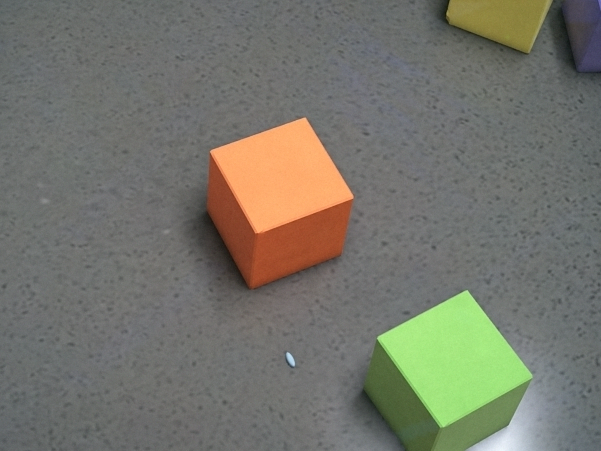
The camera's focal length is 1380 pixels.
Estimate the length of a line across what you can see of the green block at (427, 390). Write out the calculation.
Actual size ≈ 7.7 cm
Edge pixels: (385, 420), (504, 338)
Size in the image = √((504 − 385)² + (420 − 338)²) = 145 px
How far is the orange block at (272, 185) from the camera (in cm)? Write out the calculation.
Actual size ≈ 7.9 cm
Edge pixels: (253, 135), (305, 268)
Size in the image = √((305 − 253)² + (268 − 135)²) = 143 px
Depth = focal length × actual size / size in the image = 1380 × 7.9 / 143 = 76.2 cm
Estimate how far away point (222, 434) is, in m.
0.70
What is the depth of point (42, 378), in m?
0.70
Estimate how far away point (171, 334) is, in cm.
72.6
